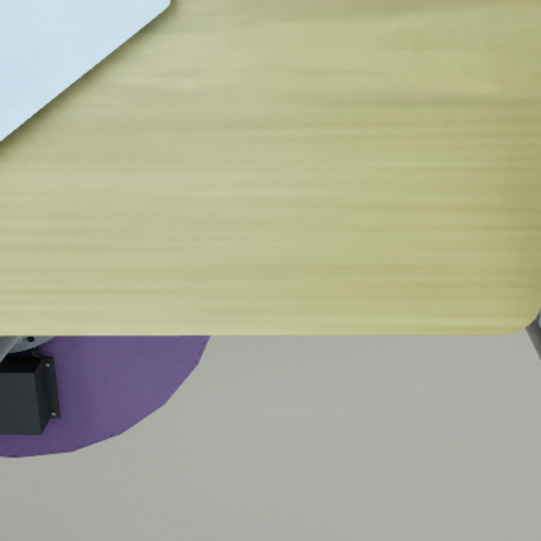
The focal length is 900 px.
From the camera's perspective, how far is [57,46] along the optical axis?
50.7 centimetres

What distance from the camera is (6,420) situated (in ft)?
3.572

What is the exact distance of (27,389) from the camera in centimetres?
107.0

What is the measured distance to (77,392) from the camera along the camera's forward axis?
43.93 inches

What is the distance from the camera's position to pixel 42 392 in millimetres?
1095

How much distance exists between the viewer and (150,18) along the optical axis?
1.644 feet

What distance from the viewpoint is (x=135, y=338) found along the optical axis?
108.3cm

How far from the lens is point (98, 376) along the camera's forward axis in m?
1.105
